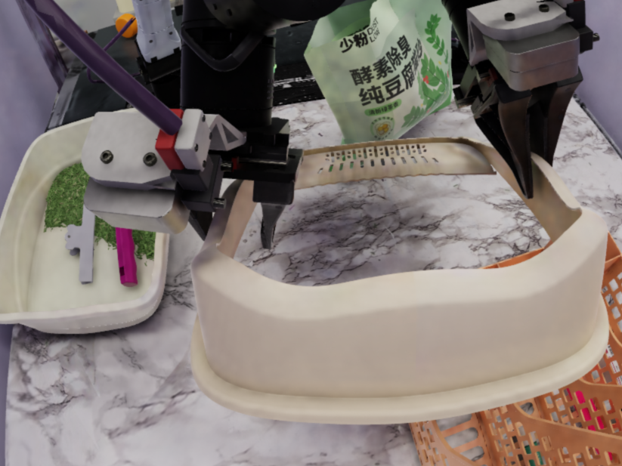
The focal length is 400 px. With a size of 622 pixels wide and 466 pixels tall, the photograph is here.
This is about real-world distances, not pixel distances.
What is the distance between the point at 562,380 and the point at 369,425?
0.923 ft

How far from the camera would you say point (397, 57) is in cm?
43.7

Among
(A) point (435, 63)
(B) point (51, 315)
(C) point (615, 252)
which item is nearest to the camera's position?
(B) point (51, 315)

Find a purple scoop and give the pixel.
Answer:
(127, 239)

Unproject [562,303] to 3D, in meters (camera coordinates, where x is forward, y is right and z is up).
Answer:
(0.165, 0.121, -0.035)

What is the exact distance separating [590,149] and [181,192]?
2.557 ft

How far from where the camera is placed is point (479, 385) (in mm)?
182

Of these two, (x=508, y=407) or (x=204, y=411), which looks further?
(x=204, y=411)

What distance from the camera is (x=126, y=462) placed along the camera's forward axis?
14.92 inches

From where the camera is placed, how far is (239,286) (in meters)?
0.183

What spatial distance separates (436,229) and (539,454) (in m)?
0.331

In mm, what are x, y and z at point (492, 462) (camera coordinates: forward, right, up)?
(370, 208, -260)

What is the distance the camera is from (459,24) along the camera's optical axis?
244mm

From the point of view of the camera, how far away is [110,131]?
148 millimetres

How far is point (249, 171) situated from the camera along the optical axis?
197mm

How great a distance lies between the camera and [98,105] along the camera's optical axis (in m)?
0.730

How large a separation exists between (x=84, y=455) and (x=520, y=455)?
20.39 inches

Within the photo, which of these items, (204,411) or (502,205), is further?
(502,205)

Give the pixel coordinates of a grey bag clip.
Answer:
(85, 236)
